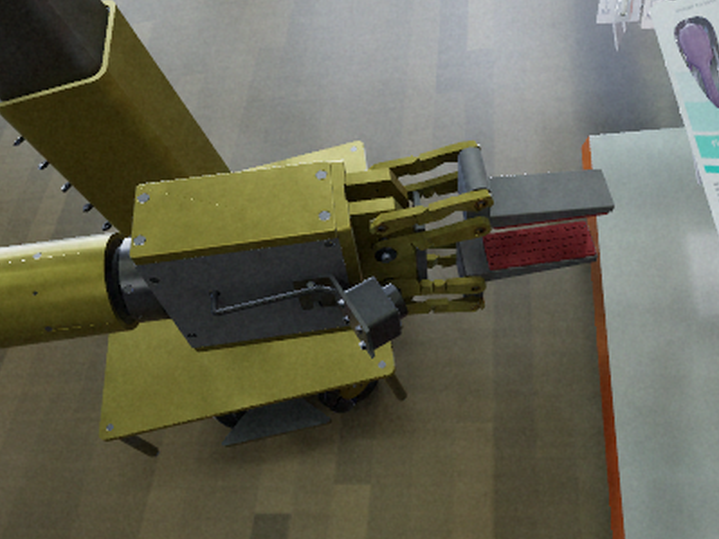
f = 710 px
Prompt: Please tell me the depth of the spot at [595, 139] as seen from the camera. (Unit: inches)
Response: 55.0 inches

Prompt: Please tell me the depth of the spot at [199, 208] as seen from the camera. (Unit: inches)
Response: 12.4 inches

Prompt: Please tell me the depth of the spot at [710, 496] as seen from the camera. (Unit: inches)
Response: 39.6 inches

